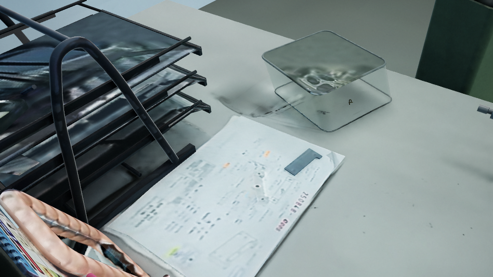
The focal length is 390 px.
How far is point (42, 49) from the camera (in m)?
0.64
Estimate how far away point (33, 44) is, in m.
0.65
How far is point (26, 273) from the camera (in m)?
0.27
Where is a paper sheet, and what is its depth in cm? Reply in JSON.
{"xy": [227, 226], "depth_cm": 56.2}
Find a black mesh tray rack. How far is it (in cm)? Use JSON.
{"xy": [90, 114], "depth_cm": 57.7}
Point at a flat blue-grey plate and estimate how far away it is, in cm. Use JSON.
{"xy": [296, 166], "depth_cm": 63.7}
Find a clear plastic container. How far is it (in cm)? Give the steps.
Position in the image: (325, 84)
Edge pixels: (281, 98), (384, 59)
Size in the image = √((384 − 281)² + (98 − 59)²) = 110 px
Physical size ≈ 20.3 cm
Depth = focal length × physical size / size in the image = 390 × 20.3 / 110 = 72.0 cm
